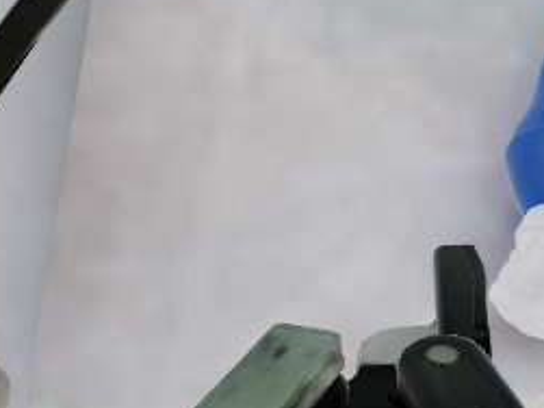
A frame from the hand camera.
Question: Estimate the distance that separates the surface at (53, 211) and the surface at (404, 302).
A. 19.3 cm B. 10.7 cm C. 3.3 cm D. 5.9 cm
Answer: B

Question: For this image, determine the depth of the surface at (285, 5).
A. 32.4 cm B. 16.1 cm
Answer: A

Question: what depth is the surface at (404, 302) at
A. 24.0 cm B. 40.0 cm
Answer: A

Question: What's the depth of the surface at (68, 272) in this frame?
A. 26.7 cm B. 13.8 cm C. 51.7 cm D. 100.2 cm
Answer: A

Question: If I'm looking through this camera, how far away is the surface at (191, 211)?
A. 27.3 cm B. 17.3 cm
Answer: A

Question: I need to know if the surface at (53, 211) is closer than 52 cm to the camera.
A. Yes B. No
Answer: A

